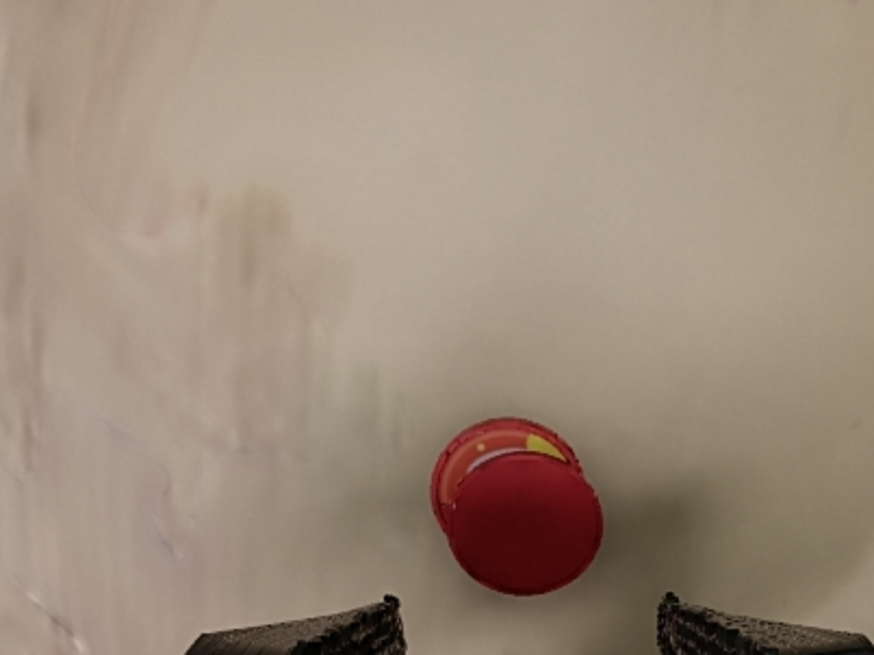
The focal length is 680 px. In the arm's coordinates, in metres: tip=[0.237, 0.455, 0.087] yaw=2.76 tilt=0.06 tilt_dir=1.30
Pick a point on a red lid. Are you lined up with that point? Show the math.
Red lid: at (558, 521)
Where the gripper would land: (531, 550)
Error right in the image ≈ 0.009 m
Error up in the image ≈ 0.011 m
Image right, in the arm's axes = (cos(yaw), sin(yaw)) = (cos(2.76), sin(2.76)) = (-0.928, 0.372)
Image up, in the arm's axes = (-sin(yaw), cos(yaw)) = (-0.372, -0.928)
Move = error right × image right + error up × image up = 0.009 × (-0.928, 0.372) + 0.011 × (-0.372, -0.928) = (-0.012, -0.007) m
New position = tip + move = (0.237, 0.455) + (-0.012, -0.007) = (0.225, 0.448) m
Distance to move = √((-0.012)² + (-0.007)²) = 0.014 m
Lined up (within 0.02 m)? 0.014 < 0.02, so yes
